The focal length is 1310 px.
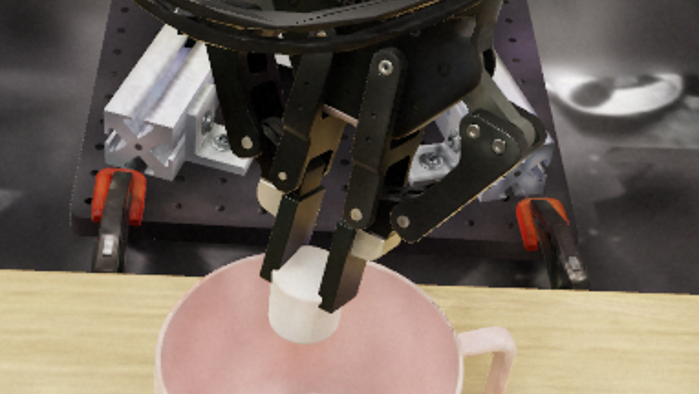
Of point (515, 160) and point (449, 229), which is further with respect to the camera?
point (449, 229)

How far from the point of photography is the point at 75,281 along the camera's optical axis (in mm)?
683

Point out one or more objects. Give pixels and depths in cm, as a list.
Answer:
- white marshmallow (297, 325): 50.0 cm

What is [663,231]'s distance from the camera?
32.76 inches

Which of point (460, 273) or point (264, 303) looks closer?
point (264, 303)

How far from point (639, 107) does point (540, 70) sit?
3.01 inches

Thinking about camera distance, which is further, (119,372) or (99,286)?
(99,286)

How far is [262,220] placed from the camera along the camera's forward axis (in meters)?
0.781

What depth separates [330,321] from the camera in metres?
0.504

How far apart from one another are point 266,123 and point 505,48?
0.480m

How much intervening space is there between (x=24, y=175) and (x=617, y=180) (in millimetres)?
380

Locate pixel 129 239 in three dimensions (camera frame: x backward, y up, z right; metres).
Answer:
(-0.780, -0.025, -0.129)

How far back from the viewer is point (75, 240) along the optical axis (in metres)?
0.775

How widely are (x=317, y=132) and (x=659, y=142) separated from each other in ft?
1.598

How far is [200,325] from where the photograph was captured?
0.578 metres

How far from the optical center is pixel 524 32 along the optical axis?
37.86 inches

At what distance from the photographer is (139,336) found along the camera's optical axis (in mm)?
658

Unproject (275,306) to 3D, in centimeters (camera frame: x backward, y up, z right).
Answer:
(-50.3, -4.2, -2.8)
